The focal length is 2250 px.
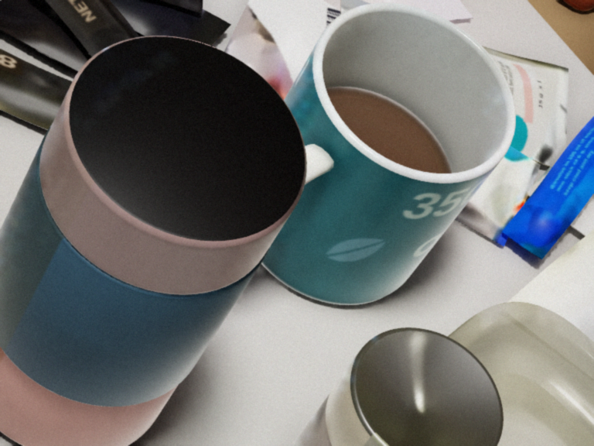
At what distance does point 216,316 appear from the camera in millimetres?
736

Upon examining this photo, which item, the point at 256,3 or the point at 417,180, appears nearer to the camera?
the point at 417,180

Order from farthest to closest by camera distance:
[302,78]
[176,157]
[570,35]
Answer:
1. [570,35]
2. [302,78]
3. [176,157]

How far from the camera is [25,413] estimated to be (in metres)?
0.777

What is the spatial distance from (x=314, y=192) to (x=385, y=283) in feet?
0.196

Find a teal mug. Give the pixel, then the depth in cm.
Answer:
(390, 109), 88.5 cm

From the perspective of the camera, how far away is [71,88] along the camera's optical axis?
0.701 meters

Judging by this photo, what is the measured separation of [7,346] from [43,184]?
73mm

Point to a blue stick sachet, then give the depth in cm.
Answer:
[558,195], 93.5 cm

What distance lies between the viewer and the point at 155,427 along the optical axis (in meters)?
0.819

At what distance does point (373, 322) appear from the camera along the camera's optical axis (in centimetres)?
88.2

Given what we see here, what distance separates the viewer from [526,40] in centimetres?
99.9

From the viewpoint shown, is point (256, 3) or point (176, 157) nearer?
point (176, 157)

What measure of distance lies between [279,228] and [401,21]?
0.171 m

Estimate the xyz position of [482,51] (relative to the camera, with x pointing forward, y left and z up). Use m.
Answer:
(0.852, -0.070, 0.065)

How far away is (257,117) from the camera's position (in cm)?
72.1

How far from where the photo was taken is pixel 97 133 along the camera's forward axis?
0.694 m

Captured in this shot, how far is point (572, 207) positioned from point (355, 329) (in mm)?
119

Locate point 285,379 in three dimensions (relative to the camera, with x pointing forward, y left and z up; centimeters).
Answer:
(85.1, 0.4, -5.9)
